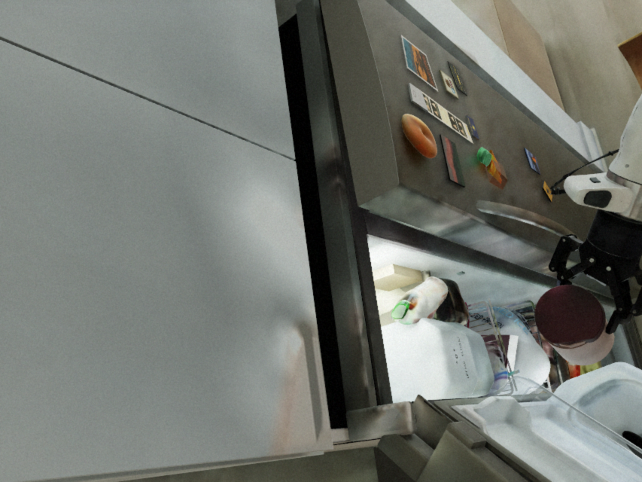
Question: At what distance from the camera does the photo strip @ (434, 106) appear in inches? Answer in a sentence.
Answer: The camera is 47.1 inches from the photo strip @ (434, 106).

Question: Find the distance between the spot at pixel (206, 29) and the camera. (Unit: inches) Answer in a sentence.
Answer: The spot at pixel (206, 29) sits about 38.2 inches away.

Question: Distance, the photo strip @ (434, 106) to the spot at pixel (206, 29) in inches? Answer in a sentence.
Answer: That's roughly 19.4 inches.

Question: What is the distance between the camera and the bagel magnet @ (421, 139) in inches? Answer in a sentence.
Answer: It's about 40.2 inches away.

Question: Measure how far the spot at pixel (410, 137) and the bagel magnet @ (421, 139) are from each other. (Unit: inches) Tell me briefly.
Answer: roughly 0.8 inches

Question: How much extra distance from the camera does the spot at pixel (285, 440) have compared with the spot at pixel (44, 433) in inches? Answer in a sentence.
Answer: It's 8.9 inches deeper.

